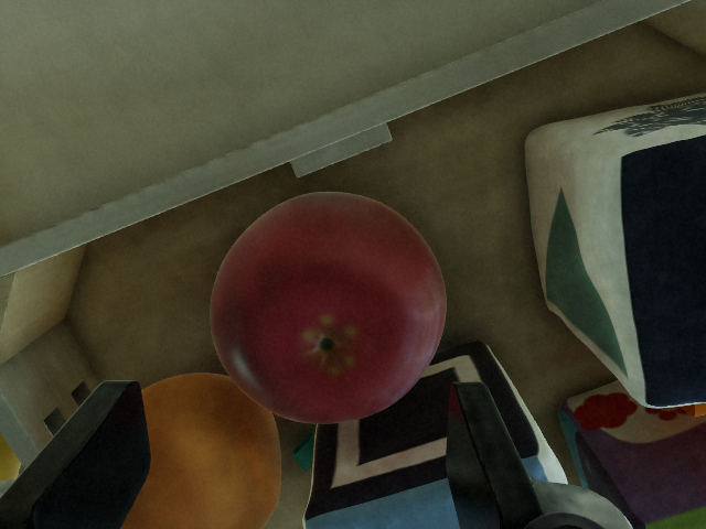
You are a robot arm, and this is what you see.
depth reading for the red apple at (328,281)	6 inches
distant one of the spot at pixel (206,196), the spot at pixel (414,85)	The spot at pixel (206,196)
sensor-to-spot at pixel (206,505) distance	7 inches
depth to the spot at pixel (333,30)	8 inches
camera proximity the spot at pixel (268,200) vs the spot at pixel (590,243)	The spot at pixel (590,243)
distance from camera to the spot at pixel (640,288)	6 inches
